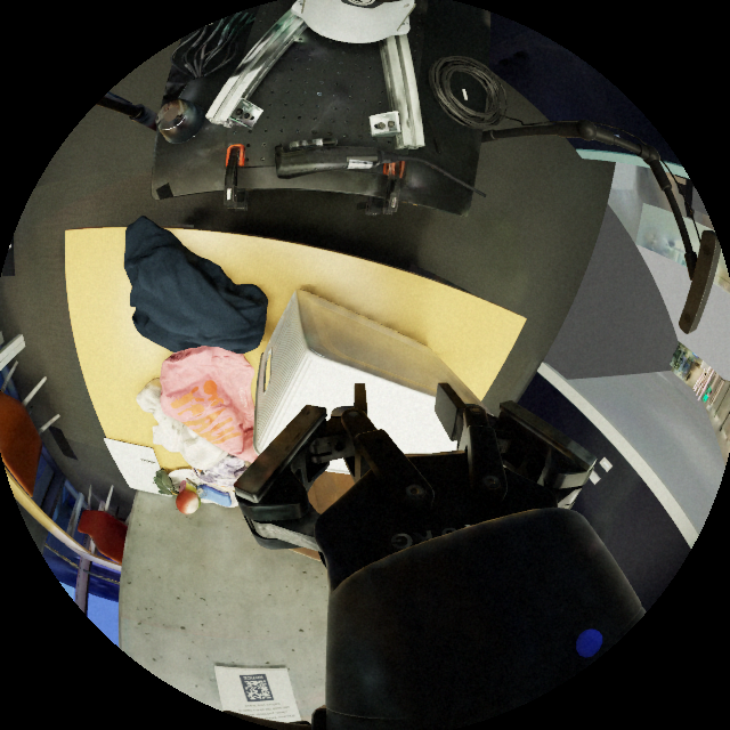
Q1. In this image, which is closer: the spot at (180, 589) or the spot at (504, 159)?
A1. spot at (180, 589)

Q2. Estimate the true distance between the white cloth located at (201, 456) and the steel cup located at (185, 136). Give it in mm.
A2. 672

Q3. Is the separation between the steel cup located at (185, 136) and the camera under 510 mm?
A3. yep

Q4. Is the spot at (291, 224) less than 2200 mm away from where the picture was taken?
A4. yep

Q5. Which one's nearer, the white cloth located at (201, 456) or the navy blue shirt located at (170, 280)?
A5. navy blue shirt

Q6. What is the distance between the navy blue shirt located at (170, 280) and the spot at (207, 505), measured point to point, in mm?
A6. 834

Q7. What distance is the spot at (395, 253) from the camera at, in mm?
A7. 1215

